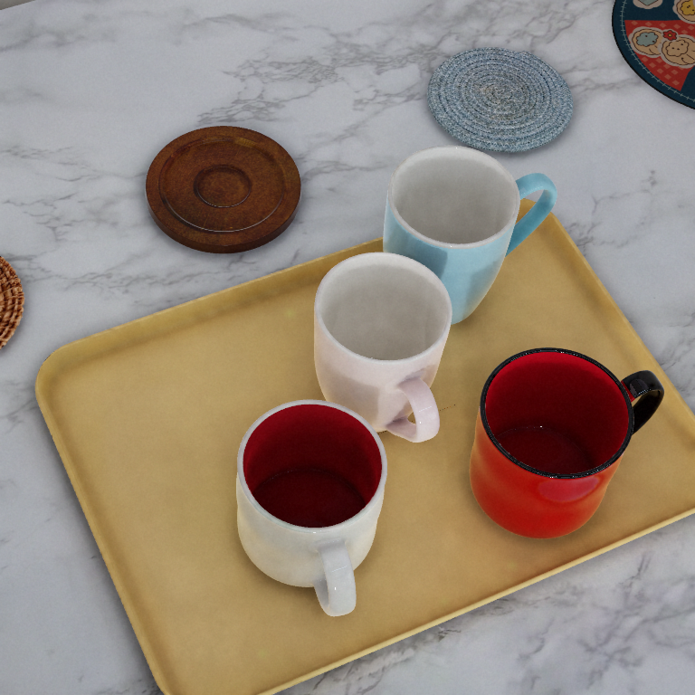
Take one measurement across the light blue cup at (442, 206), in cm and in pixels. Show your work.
Physical span ≈ 8.9 cm
Edge pixels: (394, 169), (506, 255)
Apparent span = √((506 − 394)² + (255 − 169)²) = 141 px
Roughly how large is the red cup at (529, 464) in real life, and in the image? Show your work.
Physical span ≈ 11.5 cm
Edge pixels: (495, 522), (593, 359)
Apparent span = √((593 − 495)² + (522 − 359)²) = 190 px
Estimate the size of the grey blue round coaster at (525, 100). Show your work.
Physical span ≈ 11.0 cm
Edge pixels: (427, 90), (572, 109)
Apparent span = √((572 − 427)² + (109 − 90)²) = 146 px
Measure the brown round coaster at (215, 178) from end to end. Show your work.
Physical span ≈ 10.9 cm
Edge pixels: (145, 190), (301, 190)
Apparent span = 301 − 145 = 156 px
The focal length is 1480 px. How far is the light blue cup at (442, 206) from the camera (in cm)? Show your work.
Distance from the camera = focal length × physical span / apparent span = 1480 × 8.9 / 141 = 93.4 cm
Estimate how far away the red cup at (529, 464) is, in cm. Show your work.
Distance from the camera = focal length × physical span / apparent span = 1480 × 11.5 / 190 = 89.6 cm
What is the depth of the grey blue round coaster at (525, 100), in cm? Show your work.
Distance from the camera = focal length × physical span / apparent span = 1480 × 11.0 / 146 = 111.5 cm
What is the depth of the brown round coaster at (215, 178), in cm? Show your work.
Distance from the camera = focal length × physical span / apparent span = 1480 × 10.9 / 156 = 103.4 cm
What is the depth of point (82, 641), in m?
0.86
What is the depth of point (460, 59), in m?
1.13
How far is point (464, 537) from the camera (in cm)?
90.5
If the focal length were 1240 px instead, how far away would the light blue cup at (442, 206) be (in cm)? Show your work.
Distance from the camera = focal length × physical span / apparent span = 1240 × 8.9 / 141 = 78.3 cm
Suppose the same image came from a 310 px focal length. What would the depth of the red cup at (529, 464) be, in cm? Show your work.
Distance from the camera = focal length × physical span / apparent span = 310 × 11.5 / 190 = 18.8 cm
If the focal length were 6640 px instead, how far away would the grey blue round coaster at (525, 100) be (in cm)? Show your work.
Distance from the camera = focal length × physical span / apparent span = 6640 × 11.0 / 146 = 500.3 cm
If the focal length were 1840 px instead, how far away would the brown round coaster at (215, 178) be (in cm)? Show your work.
Distance from the camera = focal length × physical span / apparent span = 1840 × 10.9 / 156 = 128.6 cm
